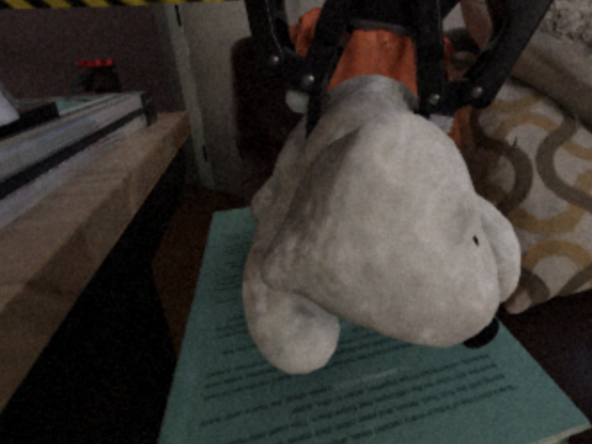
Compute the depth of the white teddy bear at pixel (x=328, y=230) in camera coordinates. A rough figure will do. 10 centimetres
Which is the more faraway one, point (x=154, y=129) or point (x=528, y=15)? point (x=154, y=129)
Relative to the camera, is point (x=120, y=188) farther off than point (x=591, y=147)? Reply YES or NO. NO
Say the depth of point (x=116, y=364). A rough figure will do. 27 centimetres
